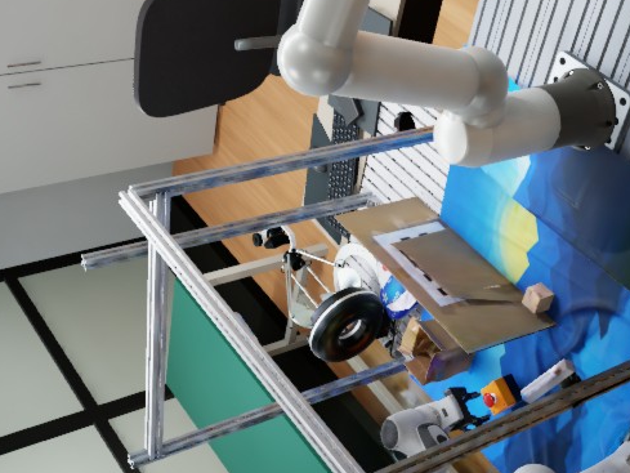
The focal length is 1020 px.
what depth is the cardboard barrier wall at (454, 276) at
2.49 metres
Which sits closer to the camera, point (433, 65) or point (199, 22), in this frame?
Point (433, 65)
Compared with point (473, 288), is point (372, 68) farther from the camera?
No
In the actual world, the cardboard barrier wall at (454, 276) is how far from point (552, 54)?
0.60 metres
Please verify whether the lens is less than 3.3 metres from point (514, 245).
Yes
